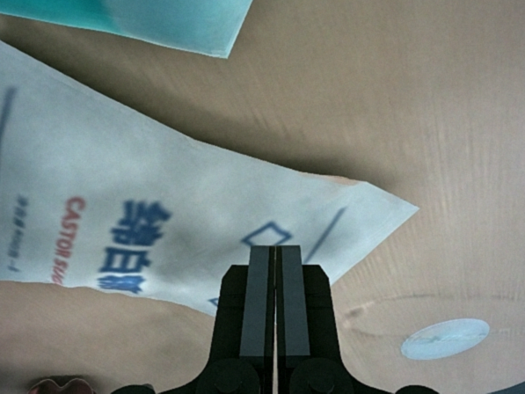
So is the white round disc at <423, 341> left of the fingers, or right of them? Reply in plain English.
Looks like right.
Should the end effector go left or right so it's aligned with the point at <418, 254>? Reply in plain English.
Right, as far as I can tell.
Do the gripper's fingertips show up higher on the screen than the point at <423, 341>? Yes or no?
Yes.
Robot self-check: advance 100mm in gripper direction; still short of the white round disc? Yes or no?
Yes.
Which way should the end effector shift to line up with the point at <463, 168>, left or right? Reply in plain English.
Right, that's it.
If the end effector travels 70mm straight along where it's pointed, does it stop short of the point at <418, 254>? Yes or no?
Yes.
